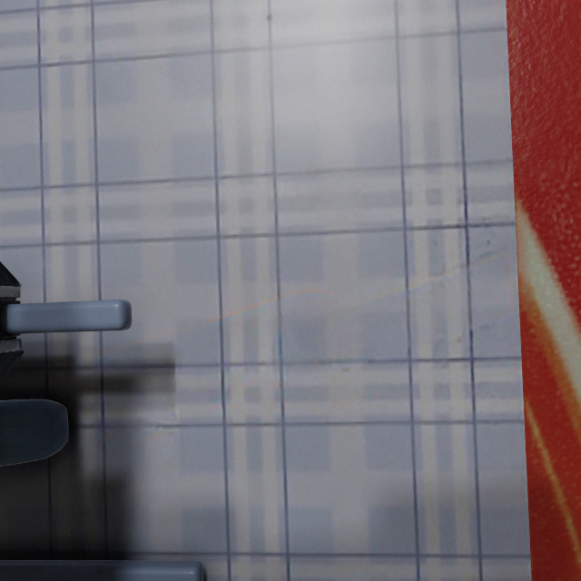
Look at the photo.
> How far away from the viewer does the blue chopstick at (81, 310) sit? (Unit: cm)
~15.4 cm
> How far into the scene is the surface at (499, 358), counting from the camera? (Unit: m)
~0.179 m
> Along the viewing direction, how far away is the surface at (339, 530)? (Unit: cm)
~18.2 cm
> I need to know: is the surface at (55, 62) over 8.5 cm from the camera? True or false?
True
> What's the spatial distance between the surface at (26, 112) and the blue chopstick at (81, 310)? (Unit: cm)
~7.6 cm
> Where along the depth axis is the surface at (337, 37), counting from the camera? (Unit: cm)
~18.6 cm
